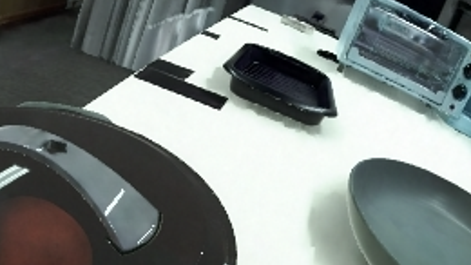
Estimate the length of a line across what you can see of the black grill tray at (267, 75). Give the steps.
True size ≈ 15.0 cm
Opposite edges: (226, 60), (336, 106)
Apparent size = √((336 - 226)² + (106 - 60)²) = 119 px
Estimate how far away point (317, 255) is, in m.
0.273
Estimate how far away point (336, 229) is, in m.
0.310
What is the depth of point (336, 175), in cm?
39.8
